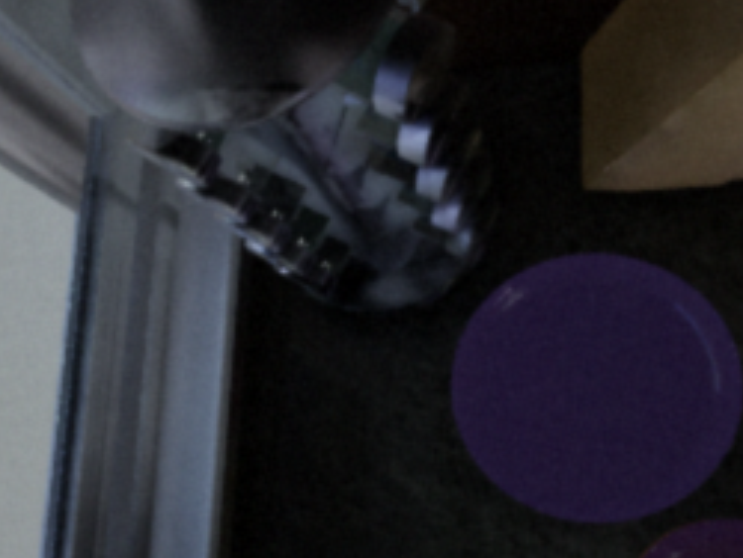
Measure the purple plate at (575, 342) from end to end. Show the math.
Real span ≈ 18.7 cm
Endpoints: (597, 252), (597, 522)
Apparent span = 522 - 252 = 270 px
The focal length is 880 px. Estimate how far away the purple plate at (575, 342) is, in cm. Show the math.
Distance from the camera = focal length × real span / apparent span = 880 × 18.7 / 270 = 60.9 cm
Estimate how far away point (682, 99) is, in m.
0.501
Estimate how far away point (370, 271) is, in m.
0.671
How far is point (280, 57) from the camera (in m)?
0.372
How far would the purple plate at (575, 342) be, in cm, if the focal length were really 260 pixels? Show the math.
Distance from the camera = focal length × real span / apparent span = 260 × 18.7 / 270 = 18.0 cm
